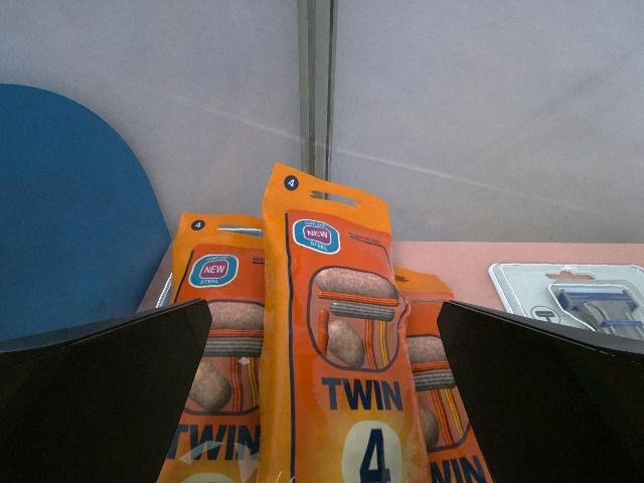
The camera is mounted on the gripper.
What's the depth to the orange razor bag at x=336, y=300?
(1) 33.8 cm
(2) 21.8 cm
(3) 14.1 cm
3
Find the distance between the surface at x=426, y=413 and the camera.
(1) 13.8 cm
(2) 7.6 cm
1
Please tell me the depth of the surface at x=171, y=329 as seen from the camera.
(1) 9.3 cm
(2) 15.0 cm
1
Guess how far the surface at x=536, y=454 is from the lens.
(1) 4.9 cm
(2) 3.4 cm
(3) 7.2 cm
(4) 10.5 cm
3
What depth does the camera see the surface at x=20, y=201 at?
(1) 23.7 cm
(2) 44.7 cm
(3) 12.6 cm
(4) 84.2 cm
3
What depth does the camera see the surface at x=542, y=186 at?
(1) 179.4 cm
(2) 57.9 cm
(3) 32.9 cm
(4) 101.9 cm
3
